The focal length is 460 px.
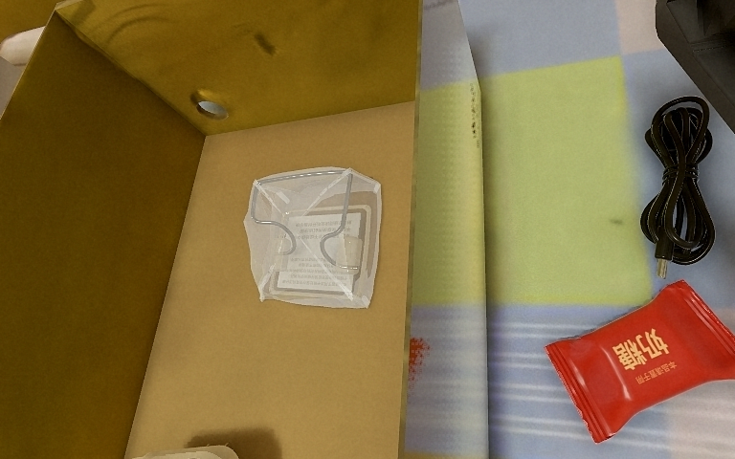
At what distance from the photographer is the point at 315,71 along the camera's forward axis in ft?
0.907

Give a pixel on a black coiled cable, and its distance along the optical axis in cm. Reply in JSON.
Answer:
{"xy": [664, 144], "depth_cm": 22.4}

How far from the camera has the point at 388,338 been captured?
0.240m

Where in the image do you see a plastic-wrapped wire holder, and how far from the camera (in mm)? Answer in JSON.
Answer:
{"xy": [326, 237], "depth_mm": 243}

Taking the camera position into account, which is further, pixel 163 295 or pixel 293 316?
pixel 163 295

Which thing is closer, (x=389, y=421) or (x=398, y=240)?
(x=389, y=421)

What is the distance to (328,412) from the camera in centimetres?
23.6

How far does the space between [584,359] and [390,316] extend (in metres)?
0.094

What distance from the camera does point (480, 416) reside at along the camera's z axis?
199 mm

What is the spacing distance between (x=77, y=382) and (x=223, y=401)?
0.077 metres

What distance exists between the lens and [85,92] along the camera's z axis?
0.860 ft

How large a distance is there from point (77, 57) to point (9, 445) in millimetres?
203

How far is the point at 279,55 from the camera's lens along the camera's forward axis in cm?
26.7

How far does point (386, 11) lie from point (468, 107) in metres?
0.064

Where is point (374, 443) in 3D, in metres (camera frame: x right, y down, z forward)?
(0.003, 0.104, 0.222)

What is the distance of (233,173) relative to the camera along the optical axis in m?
0.329

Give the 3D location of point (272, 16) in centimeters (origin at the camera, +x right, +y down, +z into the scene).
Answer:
(-5.0, -11.2, 24.0)

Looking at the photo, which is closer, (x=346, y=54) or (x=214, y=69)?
(x=346, y=54)

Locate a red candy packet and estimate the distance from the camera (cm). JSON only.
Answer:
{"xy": [634, 359], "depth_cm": 18.6}

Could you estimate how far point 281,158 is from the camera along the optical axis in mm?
317
